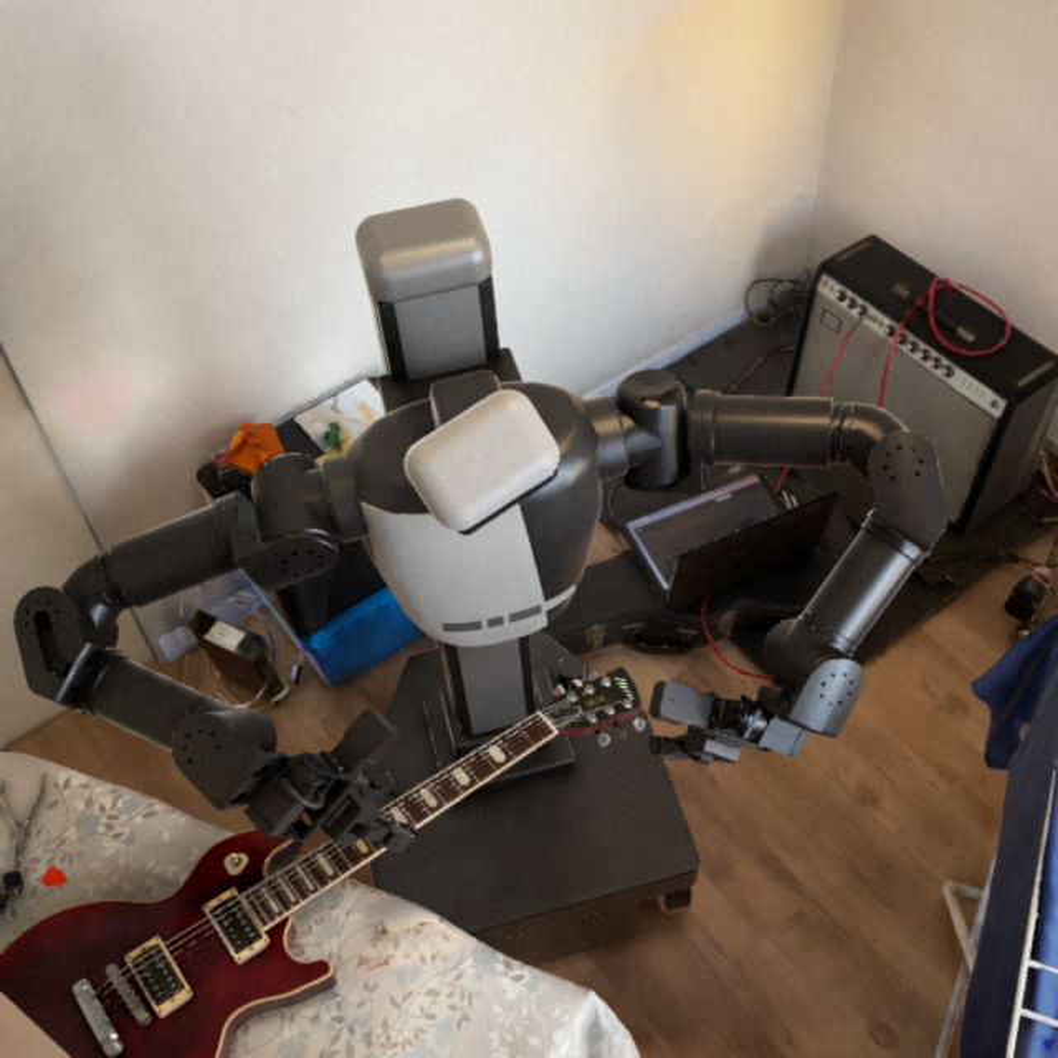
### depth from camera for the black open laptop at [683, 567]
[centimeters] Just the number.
265

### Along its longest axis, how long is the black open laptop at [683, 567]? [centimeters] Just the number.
47

